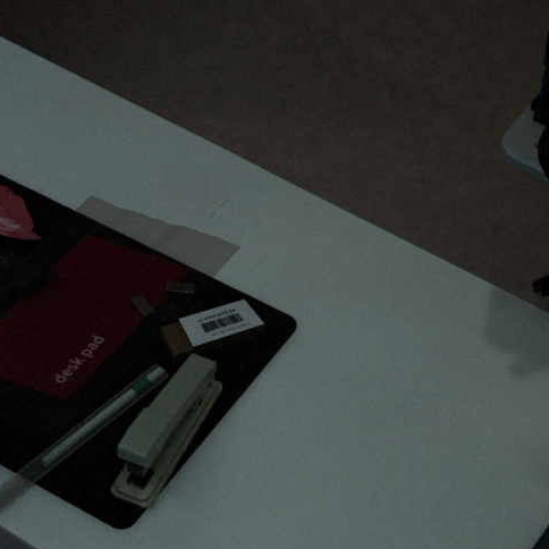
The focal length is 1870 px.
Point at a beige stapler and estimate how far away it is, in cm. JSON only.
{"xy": [167, 420], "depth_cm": 160.9}
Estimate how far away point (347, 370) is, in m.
1.728
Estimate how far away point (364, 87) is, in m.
3.114
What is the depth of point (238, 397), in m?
1.703
